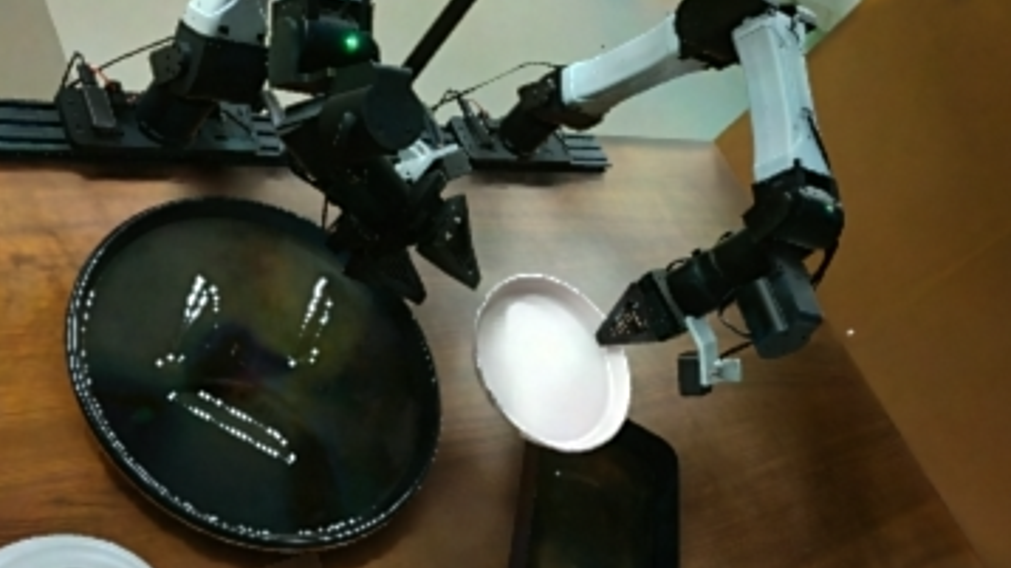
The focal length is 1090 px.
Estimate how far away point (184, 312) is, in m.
0.981
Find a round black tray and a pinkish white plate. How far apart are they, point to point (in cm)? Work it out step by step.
Round black tray: pixel (213, 337), depth ≈ 98.1 cm
Pinkish white plate: pixel (537, 374), depth ≈ 107.4 cm
Gap across the image ≈ 29.6 cm
Depth gap = 107.4 − 98.1 = 9.3 cm
Straight-line distance = √(gap across the image² + depth gap²) = √(29.6² + 9.3²) = 31.0 cm
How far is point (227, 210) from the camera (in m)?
1.078
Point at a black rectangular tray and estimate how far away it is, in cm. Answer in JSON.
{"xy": [594, 510], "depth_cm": 113.5}
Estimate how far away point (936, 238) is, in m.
1.631
